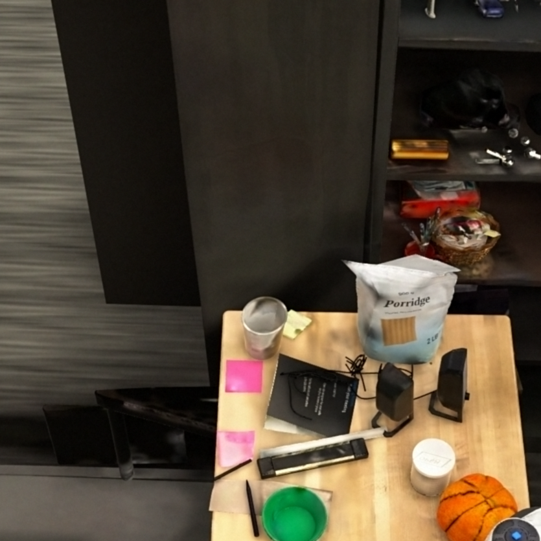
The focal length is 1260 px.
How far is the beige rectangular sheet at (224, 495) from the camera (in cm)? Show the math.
True span: about 6.9 cm
Edges: (211, 494), (247, 497)
Apparent span = sqrt((247 - 211)^2 + (497 - 494)^2) = 36 px
Depth = focal length * true span / apparent span = 1260 * 6.9 / 36 = 241.5 cm
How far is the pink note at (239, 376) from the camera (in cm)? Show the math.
True span: about 7.4 cm
Edges: (225, 376), (262, 377)
Apparent span = sqrt((262 - 225)^2 + (377 - 376)^2) = 37 px
Depth = focal length * true span / apparent span = 1260 * 7.4 / 37 = 252.0 cm
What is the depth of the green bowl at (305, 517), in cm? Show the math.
True span: about 12.1 cm
Edges: (271, 495), (317, 540)
Apparent span = sqrt((317 - 271)^2 + (540 - 495)^2) = 64 px
Depth = focal length * true span / apparent span = 1260 * 12.1 / 64 = 238.2 cm
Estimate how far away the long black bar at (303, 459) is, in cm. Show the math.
True span: about 21.3 cm
Edges: (258, 469), (366, 447)
Apparent span = sqrt((366 - 258)^2 + (469 - 447)^2) = 110 px
Depth = focal length * true span / apparent span = 1260 * 21.3 / 110 = 244.0 cm
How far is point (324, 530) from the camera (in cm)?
235.5
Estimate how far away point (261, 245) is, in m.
2.836
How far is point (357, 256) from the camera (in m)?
2.898
